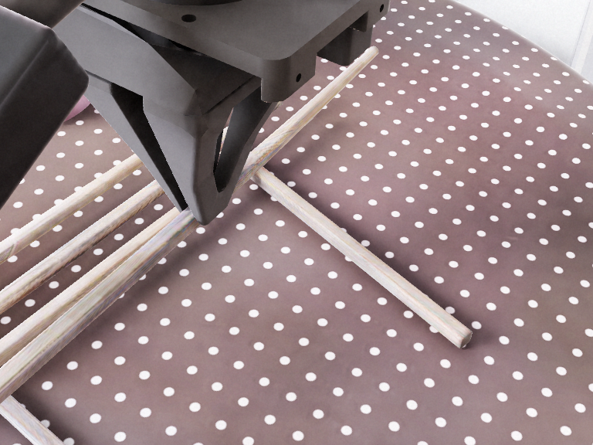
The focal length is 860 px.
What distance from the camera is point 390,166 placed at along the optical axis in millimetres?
414

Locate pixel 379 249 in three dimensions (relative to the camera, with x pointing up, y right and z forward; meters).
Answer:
(-0.012, 0.036, 0.373)

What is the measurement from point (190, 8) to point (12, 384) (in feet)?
0.401

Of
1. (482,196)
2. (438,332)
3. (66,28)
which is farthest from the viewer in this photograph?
(482,196)

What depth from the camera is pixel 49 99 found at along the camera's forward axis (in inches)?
7.60

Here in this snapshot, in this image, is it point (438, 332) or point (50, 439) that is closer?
point (50, 439)

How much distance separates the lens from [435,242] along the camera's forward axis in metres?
0.377

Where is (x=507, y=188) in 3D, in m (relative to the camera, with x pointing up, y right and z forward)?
(0.016, 0.099, 0.405)

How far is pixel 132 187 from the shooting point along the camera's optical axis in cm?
39.7

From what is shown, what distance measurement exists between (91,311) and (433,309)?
0.445ft

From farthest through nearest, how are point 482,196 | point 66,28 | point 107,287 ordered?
point 482,196 > point 107,287 > point 66,28

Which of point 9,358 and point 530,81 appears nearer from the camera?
point 9,358

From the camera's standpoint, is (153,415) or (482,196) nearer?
(153,415)

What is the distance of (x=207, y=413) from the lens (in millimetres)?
310

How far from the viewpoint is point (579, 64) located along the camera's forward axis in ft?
2.156

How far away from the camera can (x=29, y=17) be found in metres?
0.198

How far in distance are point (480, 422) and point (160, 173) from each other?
0.478ft

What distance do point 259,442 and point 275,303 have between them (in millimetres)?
64

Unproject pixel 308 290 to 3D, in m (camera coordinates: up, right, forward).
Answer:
(-0.028, 0.005, 0.355)

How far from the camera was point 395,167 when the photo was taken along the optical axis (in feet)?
1.356

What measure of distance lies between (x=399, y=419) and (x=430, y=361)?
30 mm

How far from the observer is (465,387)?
324mm

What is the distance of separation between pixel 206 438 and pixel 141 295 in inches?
2.86
